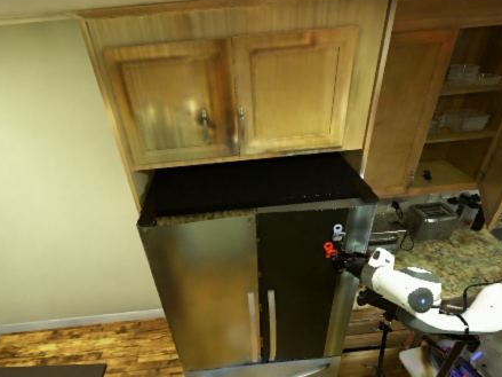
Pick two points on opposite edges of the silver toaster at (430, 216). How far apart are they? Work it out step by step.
Actual span ≈ 25.2 cm
Opposite edges: (429, 202), (433, 239)
Apparent span = √((433 - 429)² + (239 - 202)²) = 37 px
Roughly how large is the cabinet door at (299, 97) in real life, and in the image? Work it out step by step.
Actual span ≈ 42.3 cm
Opposite edges: (293, 31), (304, 149)
Apparent span = √((304 - 293)² + (149 - 31)²) = 119 px
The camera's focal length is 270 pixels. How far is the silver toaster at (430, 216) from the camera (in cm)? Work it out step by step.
Depth = focal length × actual span / apparent span = 270 × 25.2 / 37 = 183.9 cm
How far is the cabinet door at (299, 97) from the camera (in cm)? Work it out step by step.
Depth = focal length × actual span / apparent span = 270 × 42.3 / 119 = 96.0 cm
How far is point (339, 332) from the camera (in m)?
1.410
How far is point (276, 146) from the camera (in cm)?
105.8
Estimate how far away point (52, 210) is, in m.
1.875
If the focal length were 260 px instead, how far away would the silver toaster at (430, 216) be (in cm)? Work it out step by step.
Depth = focal length × actual span / apparent span = 260 × 25.2 / 37 = 177.1 cm
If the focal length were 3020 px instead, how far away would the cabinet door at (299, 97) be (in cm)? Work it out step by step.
Depth = focal length × actual span / apparent span = 3020 × 42.3 / 119 = 1073.5 cm
